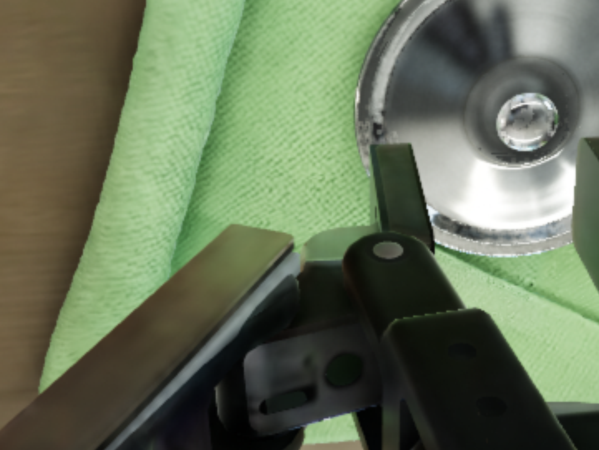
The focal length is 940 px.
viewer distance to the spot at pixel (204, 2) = 24.0 cm.
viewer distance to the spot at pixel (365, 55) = 26.8 cm.
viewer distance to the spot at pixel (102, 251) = 28.4 cm.
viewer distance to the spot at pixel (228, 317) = 10.8 cm.
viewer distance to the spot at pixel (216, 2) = 24.1 cm.
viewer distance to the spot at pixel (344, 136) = 28.5 cm.
